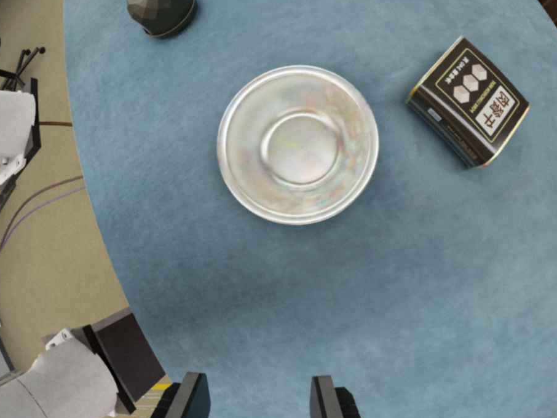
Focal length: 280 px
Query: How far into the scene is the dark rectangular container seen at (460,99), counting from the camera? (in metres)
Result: 0.183 metres.
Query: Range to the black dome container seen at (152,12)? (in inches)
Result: About 9.3 inches.
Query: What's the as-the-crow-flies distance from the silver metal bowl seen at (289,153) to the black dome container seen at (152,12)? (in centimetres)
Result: Roughly 23.0 centimetres.
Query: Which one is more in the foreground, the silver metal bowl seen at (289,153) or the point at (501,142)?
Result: The point at (501,142) is closer.
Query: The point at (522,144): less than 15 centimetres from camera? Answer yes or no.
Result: no
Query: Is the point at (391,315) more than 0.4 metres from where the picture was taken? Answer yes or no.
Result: no
